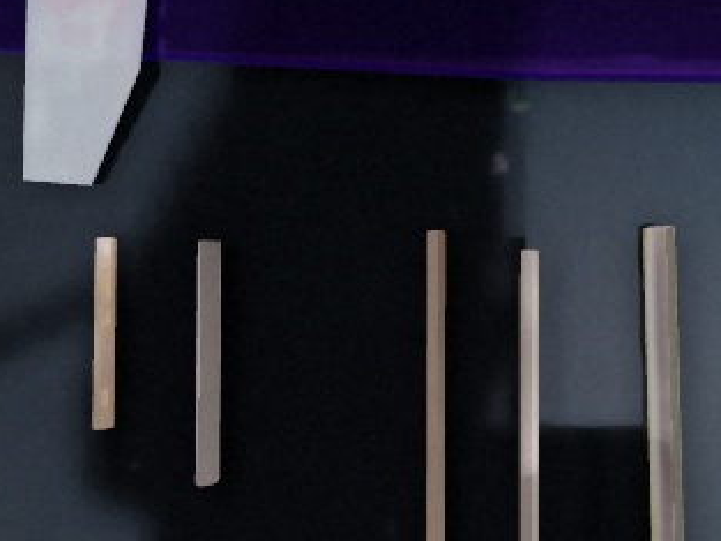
Is the camera more than 0.1 meters away from the point at (438,348)? (yes/no)
Yes
Which lies at a shorter distance from the camera: the point at (395,37) or the point at (659,293)?
It's the point at (659,293).
Depth to the point at (454,61), please. [metres]
That's 0.14 meters.
how far away is the point at (641,21) from the camera in this shot
[metres]
Roughly 0.13 meters.
Say which is nearer to the lens: the point at (692,17) or the point at (86,176).
Looks like the point at (692,17).
Find the distance between the point at (659,293) and the point at (454,61). [metres]
Somewhere around 0.07 meters.
